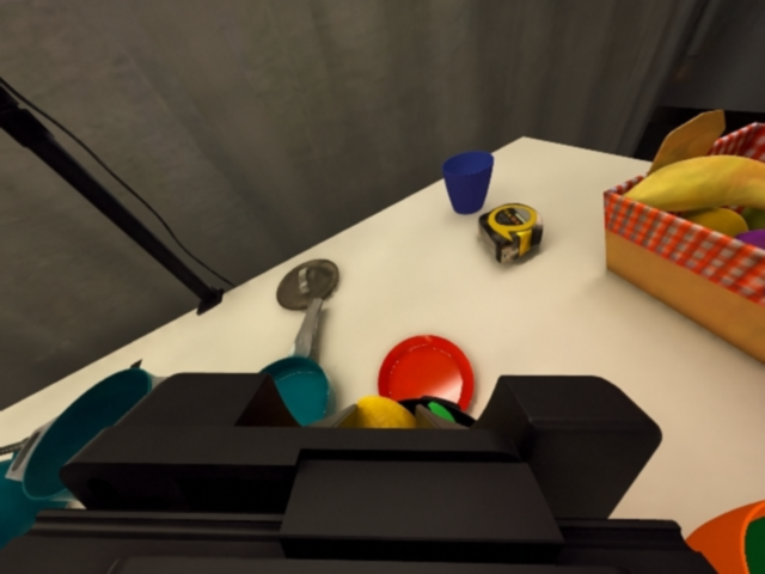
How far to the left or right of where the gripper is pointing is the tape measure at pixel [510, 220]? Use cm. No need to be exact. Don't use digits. right: sixteen centimetres
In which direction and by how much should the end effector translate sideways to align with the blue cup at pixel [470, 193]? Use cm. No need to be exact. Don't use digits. right: thirteen centimetres
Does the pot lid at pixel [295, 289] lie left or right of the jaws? left
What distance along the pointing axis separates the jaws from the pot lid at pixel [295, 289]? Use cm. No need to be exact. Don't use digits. twenty-six centimetres
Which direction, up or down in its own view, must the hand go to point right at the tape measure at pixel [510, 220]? up
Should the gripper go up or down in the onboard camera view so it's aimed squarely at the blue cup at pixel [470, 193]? up
